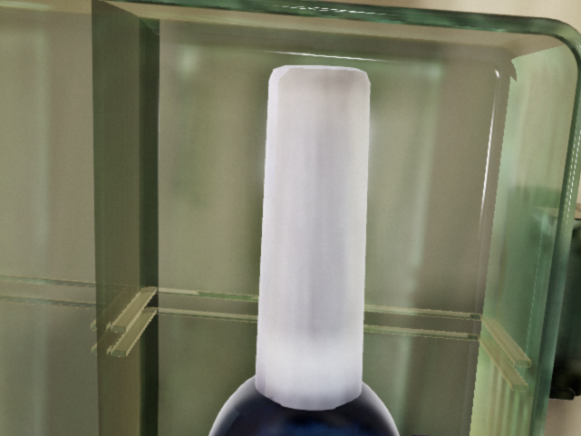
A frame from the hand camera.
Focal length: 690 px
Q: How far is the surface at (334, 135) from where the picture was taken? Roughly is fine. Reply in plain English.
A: Relative to the camera, the surface at (334, 135) sits at a depth of 9cm.
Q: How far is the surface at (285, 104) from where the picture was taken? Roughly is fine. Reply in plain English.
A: Relative to the camera, the surface at (285, 104) sits at a depth of 9cm.
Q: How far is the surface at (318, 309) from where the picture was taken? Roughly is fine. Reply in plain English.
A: Relative to the camera, the surface at (318, 309) sits at a depth of 10cm.
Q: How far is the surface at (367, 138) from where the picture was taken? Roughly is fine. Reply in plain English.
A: Relative to the camera, the surface at (367, 138) sits at a depth of 10cm.
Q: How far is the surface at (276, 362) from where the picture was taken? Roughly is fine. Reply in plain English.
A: Relative to the camera, the surface at (276, 362) sits at a depth of 10cm.
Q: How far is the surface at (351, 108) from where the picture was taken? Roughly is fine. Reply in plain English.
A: Relative to the camera, the surface at (351, 108) sits at a depth of 9cm.
